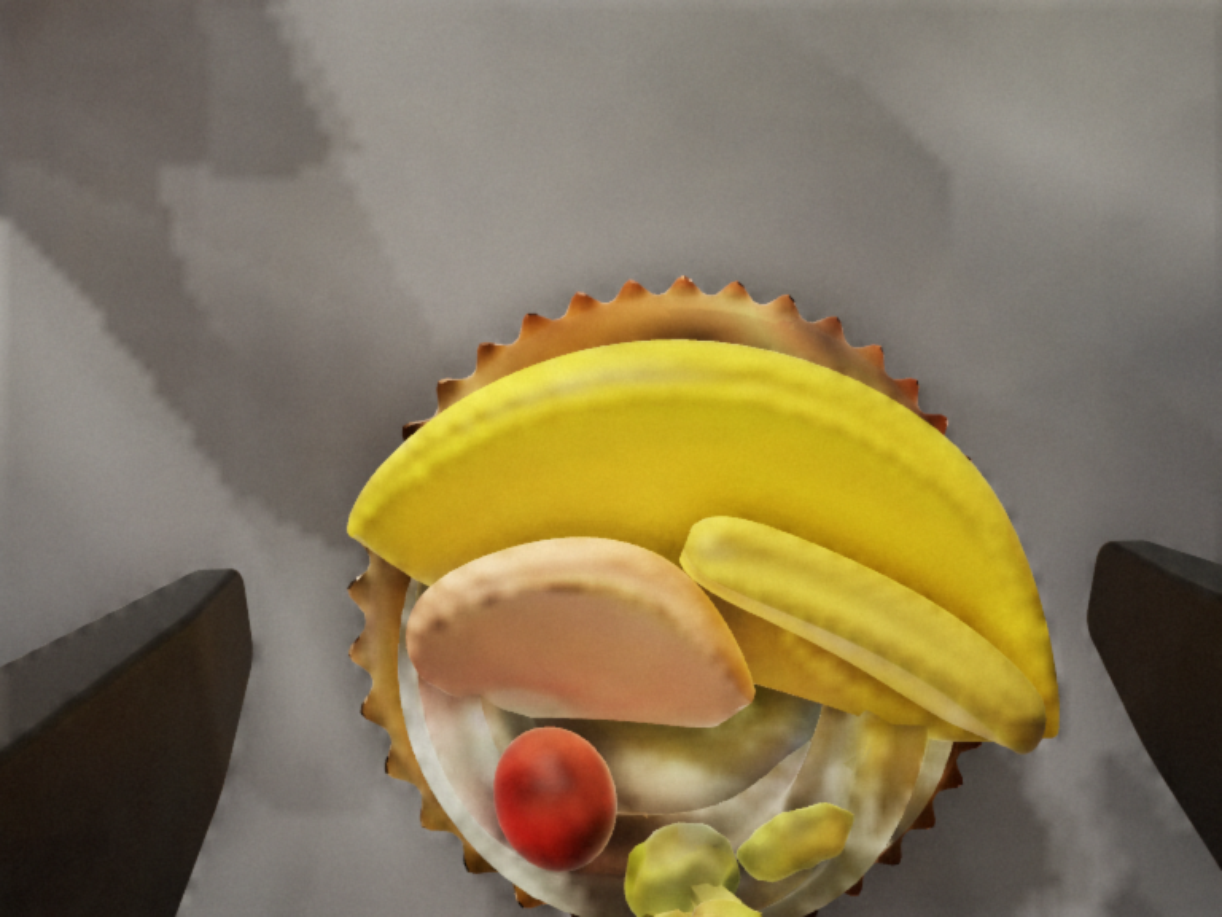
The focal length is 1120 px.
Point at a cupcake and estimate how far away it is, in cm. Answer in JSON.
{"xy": [656, 672], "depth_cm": 8.9}
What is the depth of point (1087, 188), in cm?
15.5
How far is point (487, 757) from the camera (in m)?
0.098
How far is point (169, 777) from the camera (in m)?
0.090
